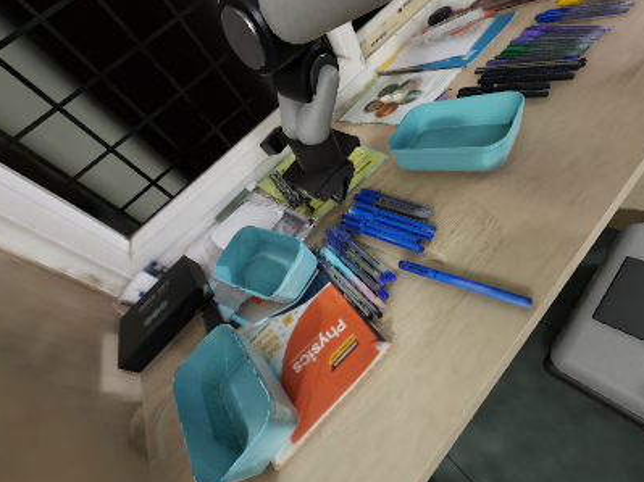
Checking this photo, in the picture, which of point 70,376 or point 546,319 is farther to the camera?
point 546,319

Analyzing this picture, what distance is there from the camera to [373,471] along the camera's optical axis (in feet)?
0.79

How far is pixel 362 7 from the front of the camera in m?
0.16

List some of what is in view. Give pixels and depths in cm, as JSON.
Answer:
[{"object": "blue textbook", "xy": [468, 58], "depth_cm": 55.2}, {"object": "turquoise plastic container", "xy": [449, 137], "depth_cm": 44.0}, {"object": "black box", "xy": [179, 281], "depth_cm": 52.1}, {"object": "bright blue pen", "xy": [504, 297], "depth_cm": 25.4}, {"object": "light blue container", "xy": [249, 402], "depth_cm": 33.6}]

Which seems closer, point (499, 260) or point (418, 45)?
point (499, 260)

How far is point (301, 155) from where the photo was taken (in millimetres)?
339

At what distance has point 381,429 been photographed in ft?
0.83

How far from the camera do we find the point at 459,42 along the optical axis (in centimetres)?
61.0

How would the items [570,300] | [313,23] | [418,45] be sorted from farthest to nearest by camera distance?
[570,300] → [418,45] → [313,23]

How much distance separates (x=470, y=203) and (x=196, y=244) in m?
0.58

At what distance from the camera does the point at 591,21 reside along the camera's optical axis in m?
0.44

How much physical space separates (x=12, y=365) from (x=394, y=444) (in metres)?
0.44

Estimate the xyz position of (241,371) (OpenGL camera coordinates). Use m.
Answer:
(-0.100, -0.170, -0.370)

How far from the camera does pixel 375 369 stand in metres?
0.29

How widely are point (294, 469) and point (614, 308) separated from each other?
2.591ft

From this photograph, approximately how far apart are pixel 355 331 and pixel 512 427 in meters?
0.76

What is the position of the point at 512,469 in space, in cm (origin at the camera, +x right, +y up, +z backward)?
(50.4, -60.0, -67.7)

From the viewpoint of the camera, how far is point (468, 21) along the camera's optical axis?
2.100 feet
